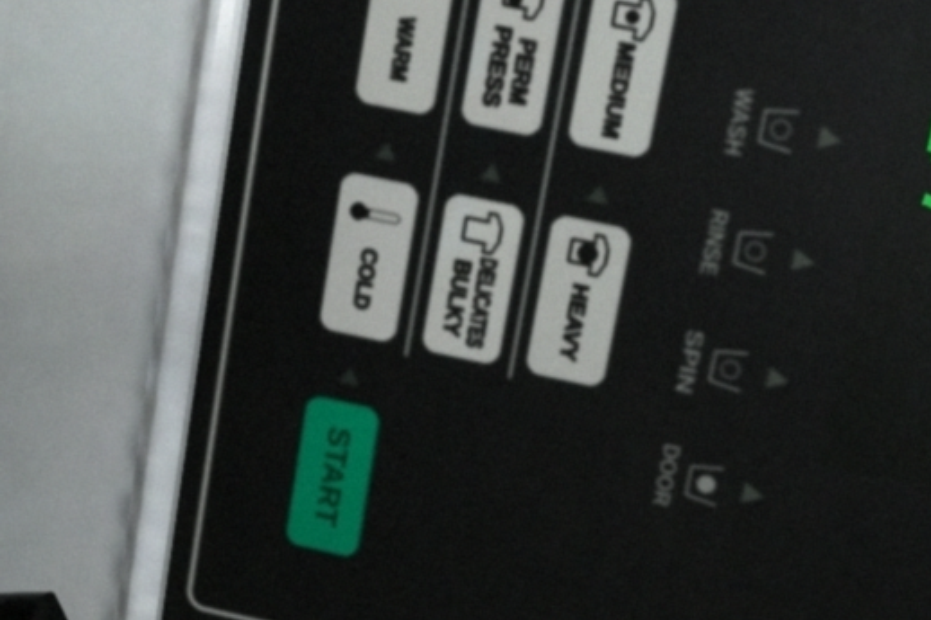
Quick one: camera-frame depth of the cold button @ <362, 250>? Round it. 7 inches.
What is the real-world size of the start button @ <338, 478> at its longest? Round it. 1 inch.
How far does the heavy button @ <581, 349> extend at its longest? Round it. 1 inch.
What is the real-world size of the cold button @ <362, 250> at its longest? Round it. 1 inch.
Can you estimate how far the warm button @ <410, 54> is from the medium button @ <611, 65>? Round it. 1 inch.
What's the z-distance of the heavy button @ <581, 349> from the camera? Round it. 7 inches.
